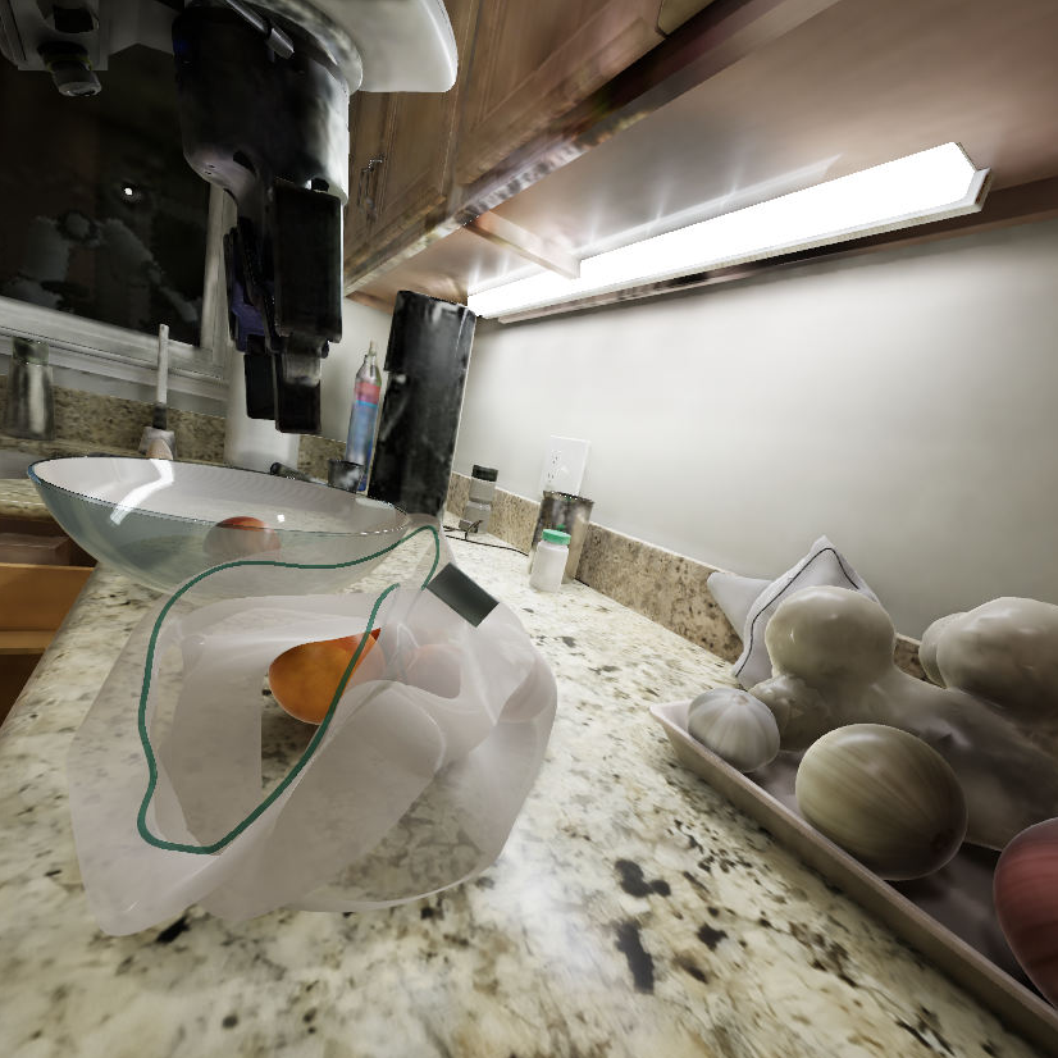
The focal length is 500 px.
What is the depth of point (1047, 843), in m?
0.218
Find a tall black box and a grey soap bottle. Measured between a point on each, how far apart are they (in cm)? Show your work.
Tall black box: at (432, 359), depth ≈ 92.2 cm
Grey soap bottle: at (23, 419), depth ≈ 97.9 cm
Difference across the image ≈ 82.0 cm
Depth difference = 97.9 − 92.2 = 5.7 cm
Straight-line distance = √(difference across the image² + depth difference²) = √(82.0² + 5.7²) = 82.2 cm
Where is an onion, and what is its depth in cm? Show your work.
Location: (854, 801)
Edge pixels: (844, 851), (926, 743)
Span in pixels = √((926 − 844)² + (851 − 743)²) = 136 px
Physical span ≈ 7.3 cm
Distance from the camera = focal length × physical span ÷ span in pixels = 500 × 7.3 ÷ 136 = 26.8 cm
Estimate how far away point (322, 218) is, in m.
0.213
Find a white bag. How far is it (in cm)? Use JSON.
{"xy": [415, 726], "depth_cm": 20.4}
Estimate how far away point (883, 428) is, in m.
0.506
